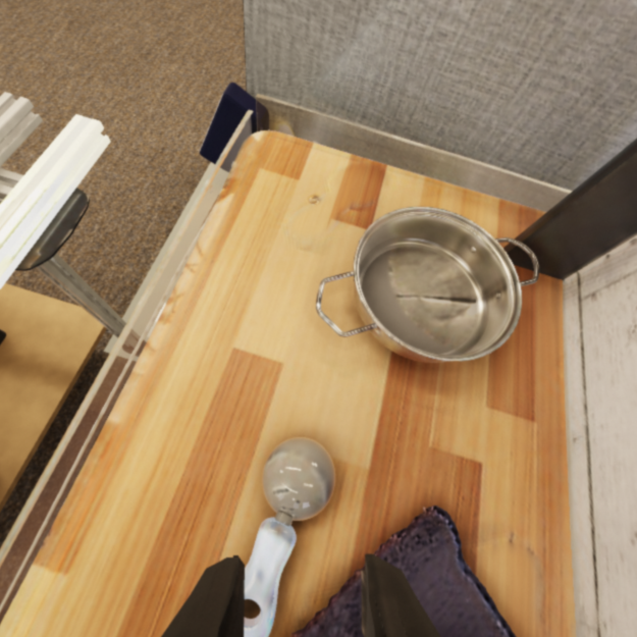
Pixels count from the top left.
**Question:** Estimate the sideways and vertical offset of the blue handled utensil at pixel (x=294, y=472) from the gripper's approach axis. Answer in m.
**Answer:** left: 0.006 / up: 0.020

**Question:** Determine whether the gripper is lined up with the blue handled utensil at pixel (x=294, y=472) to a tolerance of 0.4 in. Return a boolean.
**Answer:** false

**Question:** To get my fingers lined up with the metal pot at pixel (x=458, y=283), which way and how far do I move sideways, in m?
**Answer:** right: 0.099

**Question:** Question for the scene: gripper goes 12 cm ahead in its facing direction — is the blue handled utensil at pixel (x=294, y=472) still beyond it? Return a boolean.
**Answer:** false

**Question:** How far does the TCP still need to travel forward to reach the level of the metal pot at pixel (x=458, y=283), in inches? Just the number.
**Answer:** 4.7

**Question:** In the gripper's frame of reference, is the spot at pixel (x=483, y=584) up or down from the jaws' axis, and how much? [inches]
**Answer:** down: 1.4

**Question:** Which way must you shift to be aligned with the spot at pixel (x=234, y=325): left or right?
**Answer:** left

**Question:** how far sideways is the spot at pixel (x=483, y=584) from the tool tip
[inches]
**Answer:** right: 3.3

